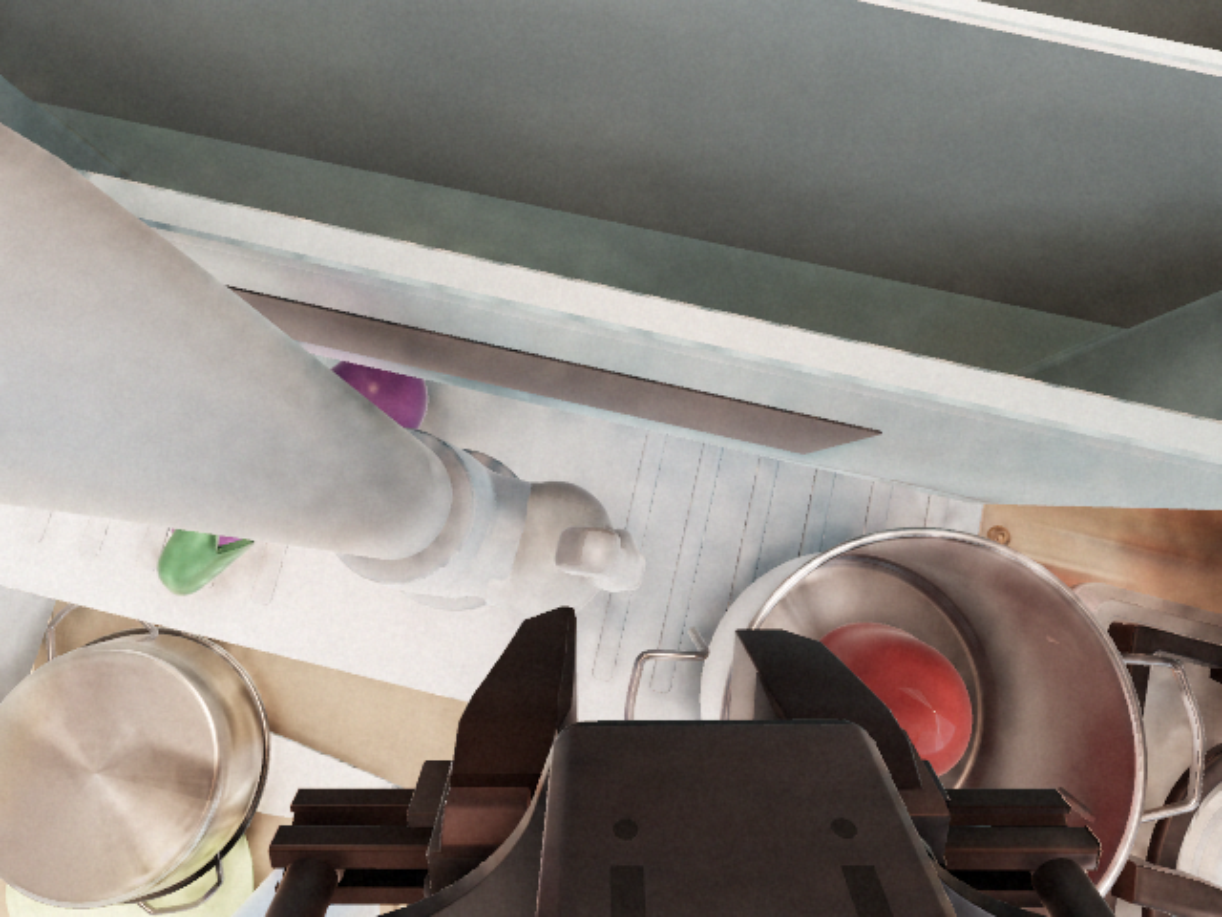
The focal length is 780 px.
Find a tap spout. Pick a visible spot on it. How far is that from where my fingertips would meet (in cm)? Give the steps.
Where the fingertips would meet: at (660, 660), depth ≈ 13.9 cm
Tap spout: at (86, 283), depth ≈ 5.1 cm
Ahead = object depth - fingertip depth = 5.1 - 13.9 = -8.8 cm
Right of the fingertips ≈ -4.3 cm
Down from the fingertips ≈ -4.7 cm
Total distance = √(ahead² + right² + down²) = √((-8.8)² + (-4.3)² + (-4.7)²) = 10.9 cm
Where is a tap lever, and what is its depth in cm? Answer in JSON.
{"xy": [589, 560], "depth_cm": 14.1}
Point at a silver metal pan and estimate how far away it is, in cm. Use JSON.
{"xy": [159, 738], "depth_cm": 27.7}
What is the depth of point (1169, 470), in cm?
10.1
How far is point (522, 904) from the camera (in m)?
0.07
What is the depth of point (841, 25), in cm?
9.3
